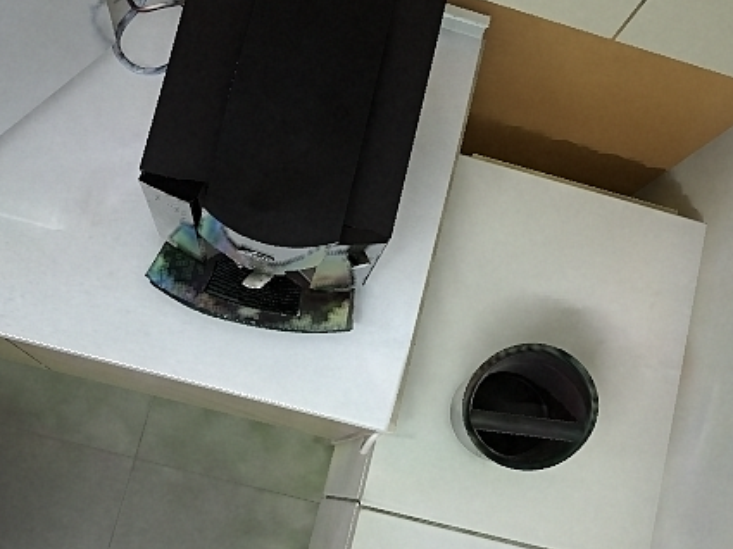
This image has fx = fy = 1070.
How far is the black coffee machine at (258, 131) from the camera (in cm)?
117.8
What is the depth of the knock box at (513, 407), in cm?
150.3
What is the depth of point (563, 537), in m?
1.605
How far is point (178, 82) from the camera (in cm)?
117.8
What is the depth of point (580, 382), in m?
1.486
